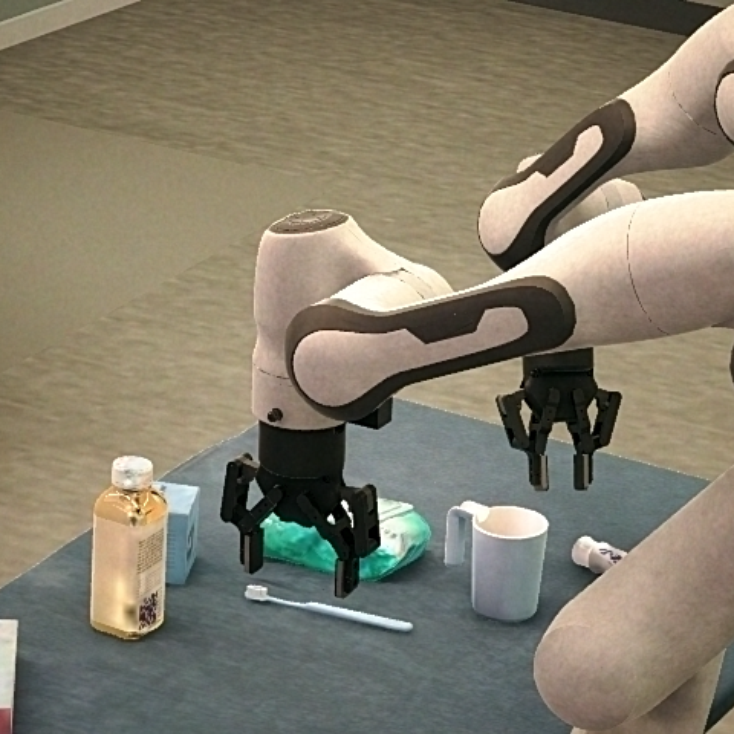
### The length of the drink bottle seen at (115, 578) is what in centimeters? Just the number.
16

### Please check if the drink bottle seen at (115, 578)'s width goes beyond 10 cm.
no

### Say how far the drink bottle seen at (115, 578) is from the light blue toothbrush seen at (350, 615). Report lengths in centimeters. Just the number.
25

